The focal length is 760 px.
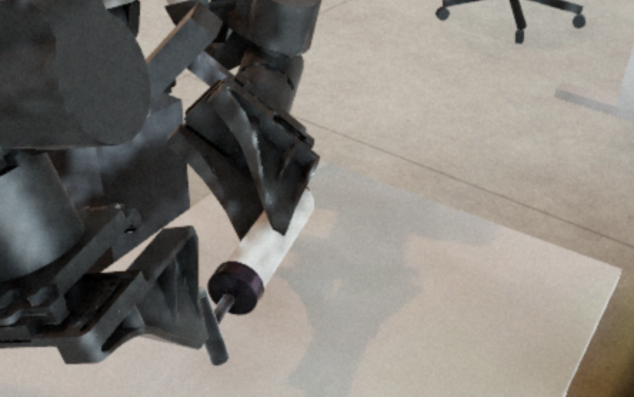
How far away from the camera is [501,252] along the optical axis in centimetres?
73.2

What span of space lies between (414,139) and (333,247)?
170.1 cm

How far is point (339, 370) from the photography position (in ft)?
1.970

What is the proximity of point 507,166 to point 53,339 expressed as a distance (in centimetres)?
205.8

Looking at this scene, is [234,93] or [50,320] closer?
[50,320]

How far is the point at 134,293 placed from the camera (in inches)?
14.41

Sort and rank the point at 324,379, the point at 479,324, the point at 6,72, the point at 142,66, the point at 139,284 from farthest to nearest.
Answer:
1. the point at 479,324
2. the point at 324,379
3. the point at 139,284
4. the point at 142,66
5. the point at 6,72

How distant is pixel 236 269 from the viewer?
0.539 m

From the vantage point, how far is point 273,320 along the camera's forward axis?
0.645m

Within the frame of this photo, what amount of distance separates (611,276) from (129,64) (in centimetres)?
53.6

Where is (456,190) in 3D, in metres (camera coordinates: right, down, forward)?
(0.399, -0.022, 2.153)

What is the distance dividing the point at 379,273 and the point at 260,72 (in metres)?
0.212

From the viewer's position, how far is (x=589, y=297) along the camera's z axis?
68.0 centimetres

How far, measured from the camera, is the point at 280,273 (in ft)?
2.284

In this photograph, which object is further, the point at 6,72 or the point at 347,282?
the point at 347,282

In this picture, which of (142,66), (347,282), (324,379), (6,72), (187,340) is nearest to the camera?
(6,72)

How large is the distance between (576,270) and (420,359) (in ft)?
0.656

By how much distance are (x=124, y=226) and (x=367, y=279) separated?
13.00 inches

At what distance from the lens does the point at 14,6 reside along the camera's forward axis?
0.957ft

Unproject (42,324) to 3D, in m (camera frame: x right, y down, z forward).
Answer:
(-0.125, 0.058, 0.350)

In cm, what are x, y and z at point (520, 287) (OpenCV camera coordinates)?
(18.7, 8.2, 68.9)

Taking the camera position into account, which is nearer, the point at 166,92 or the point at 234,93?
the point at 234,93

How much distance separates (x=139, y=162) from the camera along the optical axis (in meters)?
0.954
